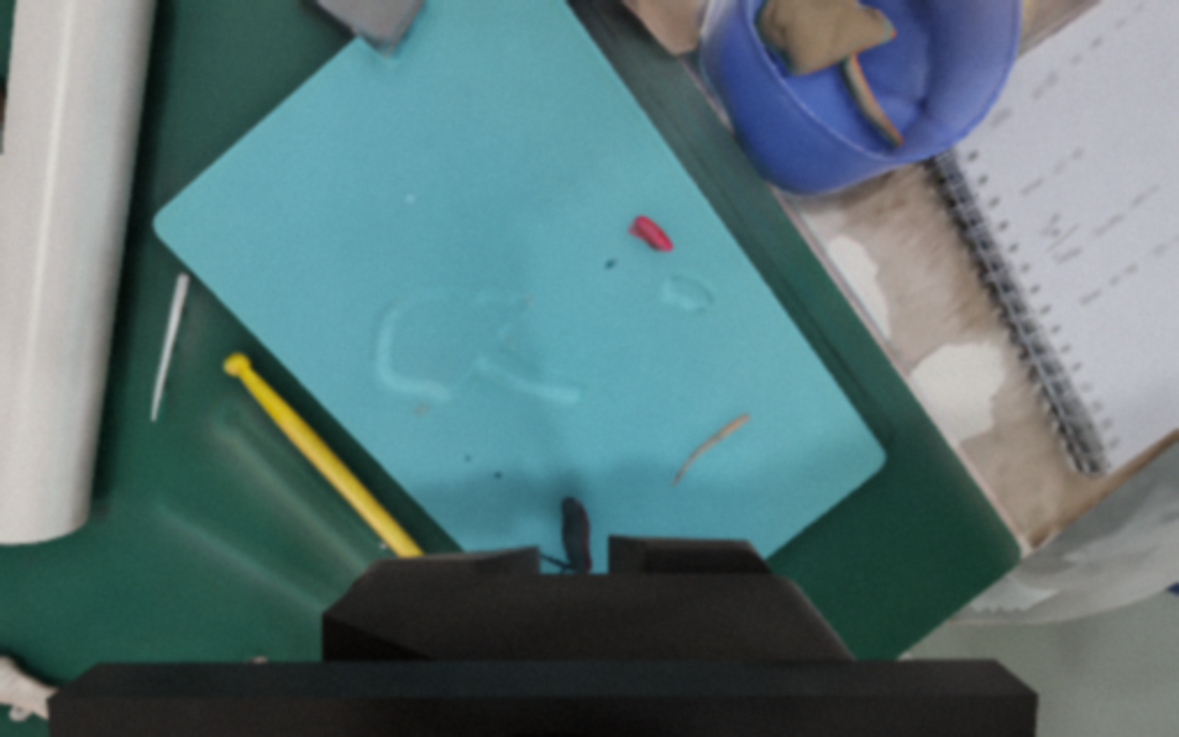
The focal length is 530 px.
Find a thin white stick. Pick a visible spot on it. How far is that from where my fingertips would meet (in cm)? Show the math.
Where the fingertips would meet: at (574, 562), depth ≈ 15.8 cm
Thin white stick: at (166, 353), depth ≈ 16.4 cm
Forward = object depth - fingertip depth = 16.4 - 15.8 = 0.6 cm
Right of the fingertips ≈ -12.6 cm
Down from the fingertips ≈ -6.3 cm
Distance = √(forward² + right² + down²) = √(0.6² + (-12.6)² + (-6.3)²) = 14.1 cm
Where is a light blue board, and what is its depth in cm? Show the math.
Location: (461, 254)
Edge pixels: (380, 462), (695, 184)
Span in the image = √((695 - 380)² + (462 - 184)²) = 420 px
Physical span ≈ 13.1 cm
Distance = focal length · physical span / span in the image = 530 · 13.1 / 420 = 16.5 cm
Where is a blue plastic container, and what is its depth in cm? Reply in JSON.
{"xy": [839, 143], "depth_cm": 14.9}
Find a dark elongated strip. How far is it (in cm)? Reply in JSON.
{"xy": [572, 542], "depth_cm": 17.4}
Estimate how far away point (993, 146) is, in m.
0.173
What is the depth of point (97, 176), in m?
0.140
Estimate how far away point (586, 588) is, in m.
0.079
